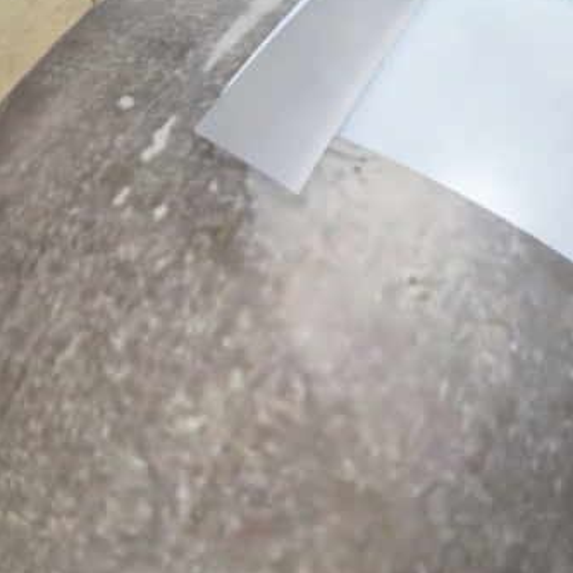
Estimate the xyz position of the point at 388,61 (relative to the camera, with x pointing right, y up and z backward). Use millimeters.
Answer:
(44, 98, -171)

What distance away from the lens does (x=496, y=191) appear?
0.493ft

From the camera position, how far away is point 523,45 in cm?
18.7

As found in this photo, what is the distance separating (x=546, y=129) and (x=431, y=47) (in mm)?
63

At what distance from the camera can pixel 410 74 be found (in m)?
0.169

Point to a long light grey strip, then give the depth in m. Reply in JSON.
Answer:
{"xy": [286, 131], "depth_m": 0.150}

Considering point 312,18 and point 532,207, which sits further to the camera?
point 312,18

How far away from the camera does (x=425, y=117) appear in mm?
161

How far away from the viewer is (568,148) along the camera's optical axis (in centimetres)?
16.3

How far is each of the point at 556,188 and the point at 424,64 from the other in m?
0.076

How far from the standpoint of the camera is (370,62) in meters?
0.166

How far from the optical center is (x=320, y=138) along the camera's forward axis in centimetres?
15.0

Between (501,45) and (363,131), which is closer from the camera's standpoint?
(363,131)

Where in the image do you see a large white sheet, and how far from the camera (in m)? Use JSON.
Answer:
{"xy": [554, 107], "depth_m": 0.171}

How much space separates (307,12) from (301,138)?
7.9cm

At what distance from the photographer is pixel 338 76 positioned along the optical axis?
0.162 metres

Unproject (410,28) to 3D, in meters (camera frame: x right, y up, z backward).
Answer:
(0.059, 0.124, -0.182)

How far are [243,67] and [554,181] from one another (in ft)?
0.437
